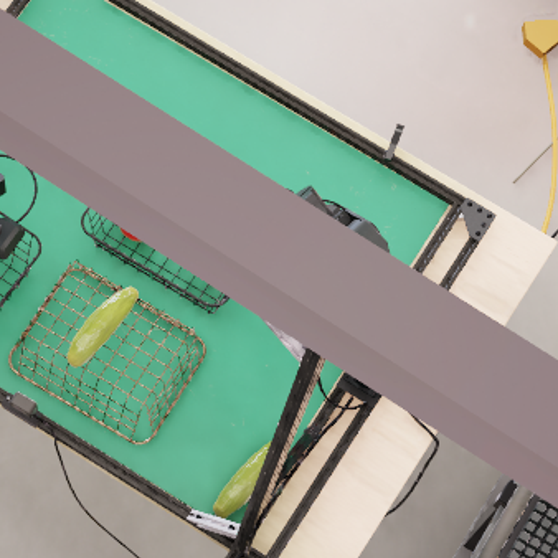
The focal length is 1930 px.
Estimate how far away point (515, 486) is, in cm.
320.5
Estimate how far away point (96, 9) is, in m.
3.491
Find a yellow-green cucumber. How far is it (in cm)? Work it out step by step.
Pixel: (113, 317)
Opposite edges: (69, 364), (131, 287)
Apparent span = √((131 − 69)² + (364 − 287)²) = 99 px
Physical span ≈ 16.5 cm
Depth = focal length × physical span ÷ apparent span = 1930 × 16.5 ÷ 99 = 321.7 cm
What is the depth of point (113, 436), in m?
3.250
